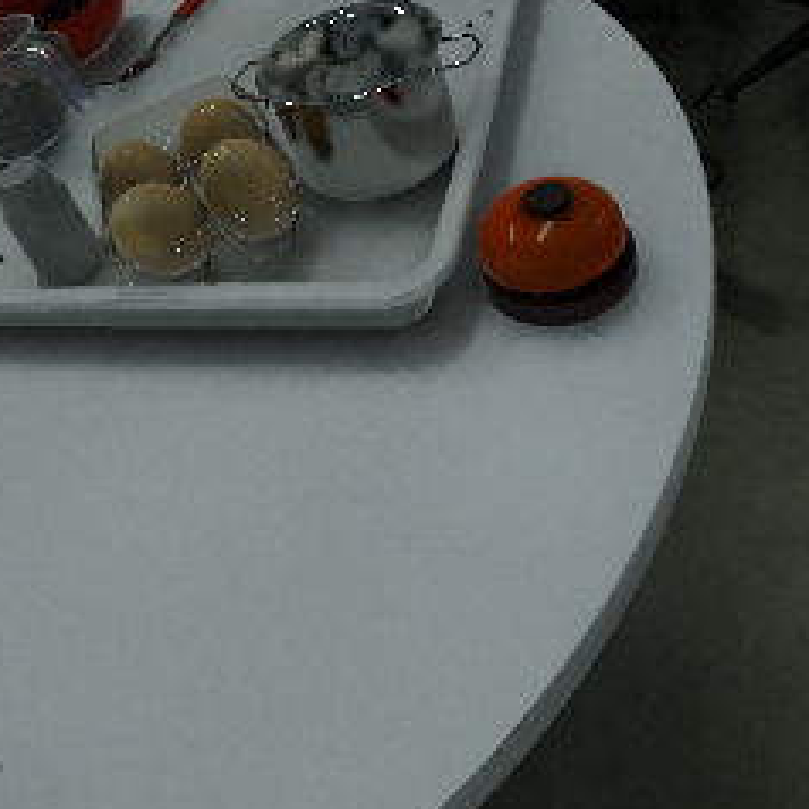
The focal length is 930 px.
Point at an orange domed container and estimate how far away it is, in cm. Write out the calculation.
Pixel: (555, 239)
Endpoints: (479, 251), (639, 251)
Apparent size = 639 − 479 = 160 px
Real size ≈ 7.0 cm
Depth = focal length × real size ÷ apparent size = 930 × 7.0 ÷ 160 = 40.7 cm
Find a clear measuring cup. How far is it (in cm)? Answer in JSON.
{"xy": [1, 110], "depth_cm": 58.7}
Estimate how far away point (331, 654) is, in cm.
31.1
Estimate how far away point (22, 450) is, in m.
0.427
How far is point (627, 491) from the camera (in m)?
0.323
